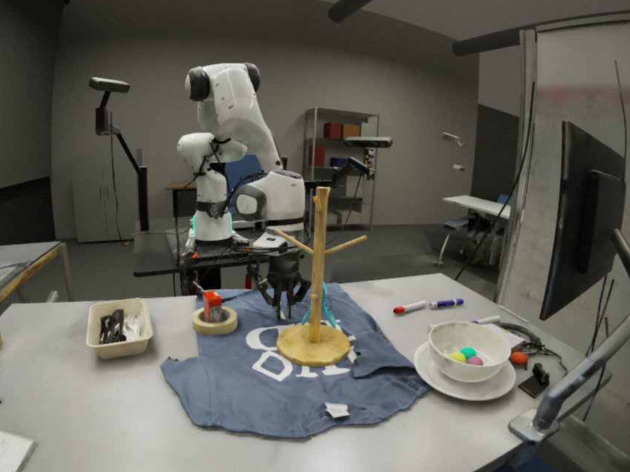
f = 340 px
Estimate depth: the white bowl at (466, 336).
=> Roughly 0.691 m.
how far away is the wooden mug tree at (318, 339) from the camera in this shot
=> Roughly 0.715 m.
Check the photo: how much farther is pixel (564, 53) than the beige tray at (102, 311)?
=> Roughly 0.342 m.
